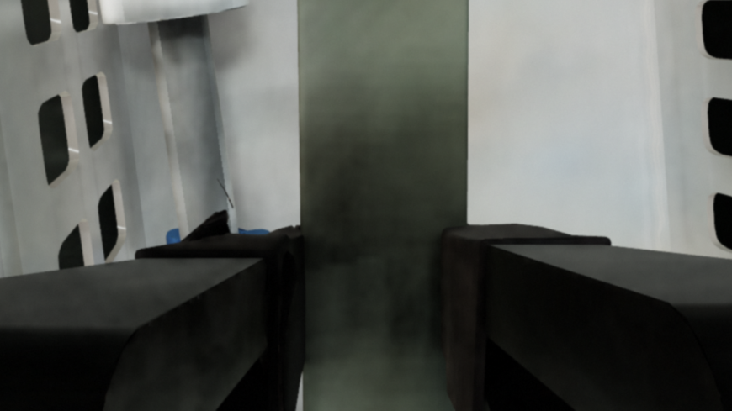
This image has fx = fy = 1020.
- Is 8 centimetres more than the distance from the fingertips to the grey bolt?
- Nope
